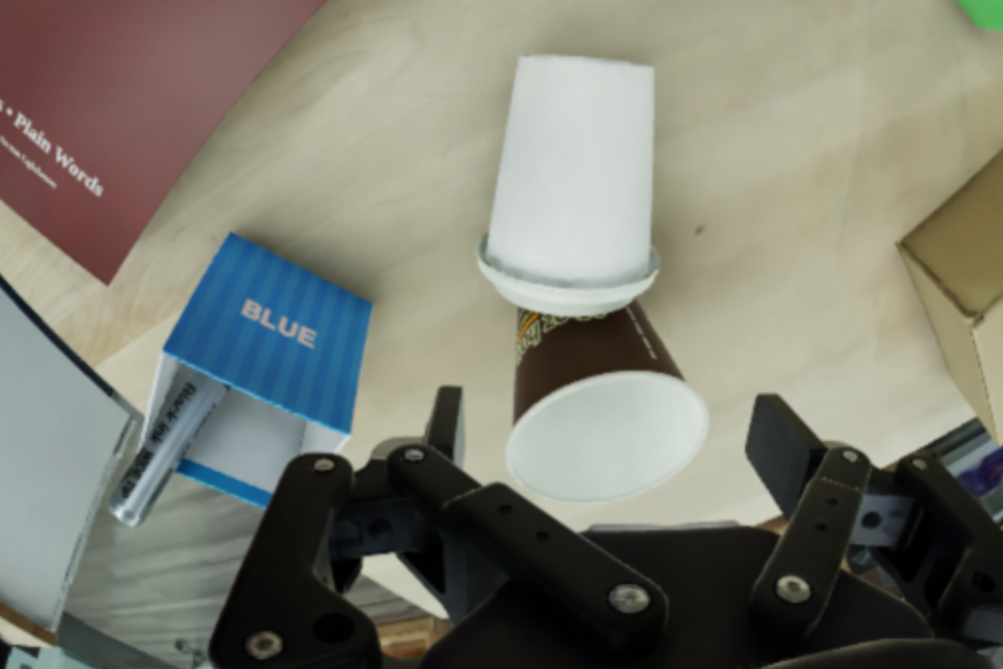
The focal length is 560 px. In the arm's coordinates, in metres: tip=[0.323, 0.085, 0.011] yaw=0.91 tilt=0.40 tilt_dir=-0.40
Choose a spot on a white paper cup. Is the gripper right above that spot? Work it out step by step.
White paper cup: at (599, 170)
Where the gripper would land: (577, 295)
Gap right in the image ≈ 0.007 m
Gap up in the image ≈ 0.045 m
Image right, in the arm's axes = (cos(yaw), sin(yaw)) = (cos(0.91), sin(0.91)) = (0.614, 0.790)
Image up, in the arm's axes = (-sin(yaw), cos(yaw)) = (-0.790, 0.614)
Move = gap right × image right + gap up × image up = 0.007 × (0.614, 0.790) + 0.045 × (-0.790, 0.614) = (-0.031, 0.033) m
Goal = tip + move = (0.323, 0.085) + (-0.031, 0.033) = (0.292, 0.118) m
Distance to move = √((-0.031)² + 0.033²) = 0.045 m
Lined up (within 0.02 m)? 0.045 ≥ 0.02, so no
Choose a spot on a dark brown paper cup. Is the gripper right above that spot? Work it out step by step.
Dark brown paper cup: at (564, 438)
Where the gripper would land: (577, 295)
Gap right in the image ≈ 0.006 m (measured parallel to the ground, though from here the point appears left of the landing spot)
Gap up in the image ≈ -0.097 m
Image right, in the arm's axes = (cos(yaw), sin(yaw)) = (cos(0.91), sin(0.91)) = (0.614, 0.790)
Image up, in the arm's axes = (-sin(yaw), cos(yaw)) = (-0.790, 0.614)
Move = gap right × image right + gap up × image up = 0.006 × (0.614, 0.790) + (-0.097) × (-0.790, 0.614) = (0.080, -0.055) m
Goal = tip + move = (0.323, 0.085) + (0.080, -0.055) = (0.403, 0.030) m
Distance to move = √(0.080² + (-0.055)²) = 0.097 m
Lined up (within 0.02 m)? 0.097 ≥ 0.02, so no
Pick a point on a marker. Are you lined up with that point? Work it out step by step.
Marker: at (158, 448)
Where the gripper would land: (577, 295)
Gap right in the image ≈ -0.196 m
Gap up in the image ≈ -0.074 m
Image right, in the arm's axes = (cos(yaw), sin(yaw)) = (cos(0.91), sin(0.91)) = (0.614, 0.790)
Image up, in the arm's axes = (-sin(yaw), cos(yaw)) = (-0.790, 0.614)
Move = gap right × image right + gap up × image up = -0.196 × (0.614, 0.790) + (-0.074) × (-0.790, 0.614) = (-0.062, -0.200) m
Goal = tip + move = (0.323, 0.085) + (-0.062, -0.200) = (0.261, -0.115) m
Distance to move = √((-0.062)² + (-0.200)²) = 0.209 m
Lined up (within 0.02 m)? 0.209 ≥ 0.02, so no
